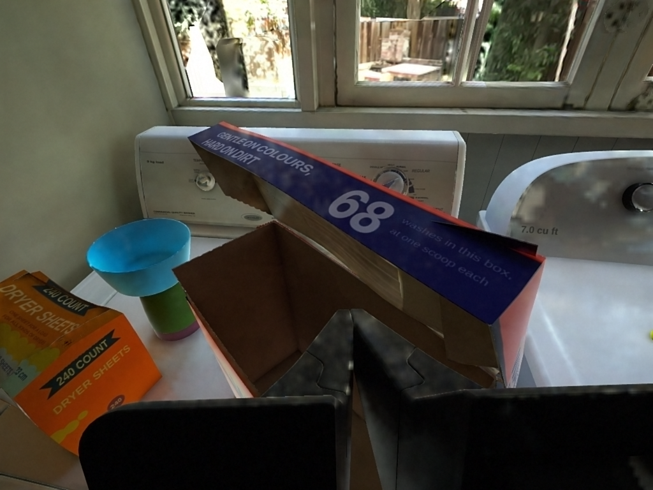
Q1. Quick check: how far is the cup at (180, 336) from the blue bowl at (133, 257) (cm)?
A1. 13.1 centimeters

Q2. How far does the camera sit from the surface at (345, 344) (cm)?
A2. 7.7 centimeters

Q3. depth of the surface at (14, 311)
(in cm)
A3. 34.7 centimeters

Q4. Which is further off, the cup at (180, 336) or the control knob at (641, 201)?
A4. The control knob

